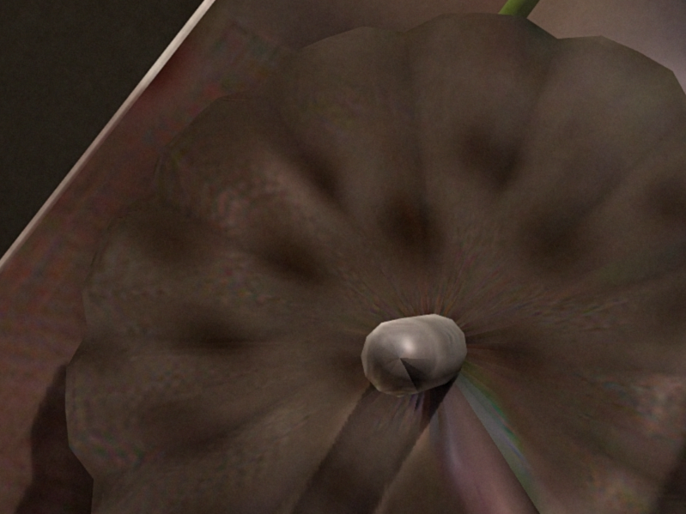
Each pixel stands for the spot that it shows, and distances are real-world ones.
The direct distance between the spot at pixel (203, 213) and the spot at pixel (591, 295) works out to 0.07 meters.
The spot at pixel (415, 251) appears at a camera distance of 0.46 meters.
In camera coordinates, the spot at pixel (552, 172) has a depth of 0.46 meters.
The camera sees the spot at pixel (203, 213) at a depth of 0.47 meters.
